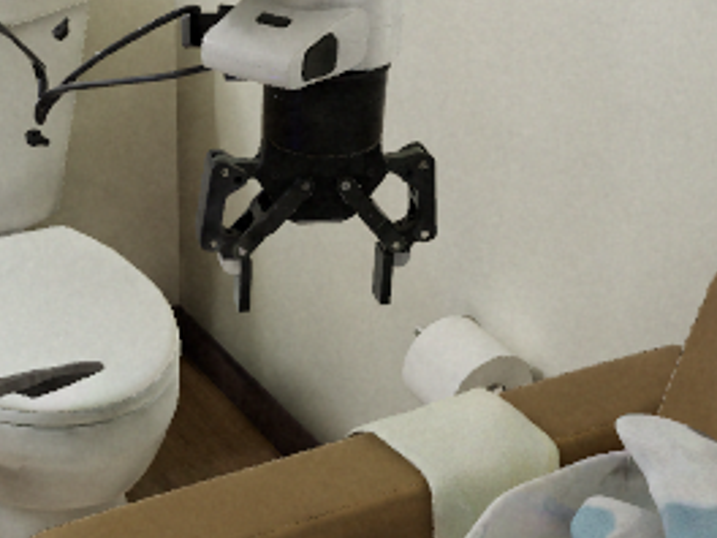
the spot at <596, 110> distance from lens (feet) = 5
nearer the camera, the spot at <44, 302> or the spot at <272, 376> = spot at <44, 302>
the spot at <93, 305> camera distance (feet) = 7
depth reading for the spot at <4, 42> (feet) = 7
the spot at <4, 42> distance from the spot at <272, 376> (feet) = 2
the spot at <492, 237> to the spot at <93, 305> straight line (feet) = 2
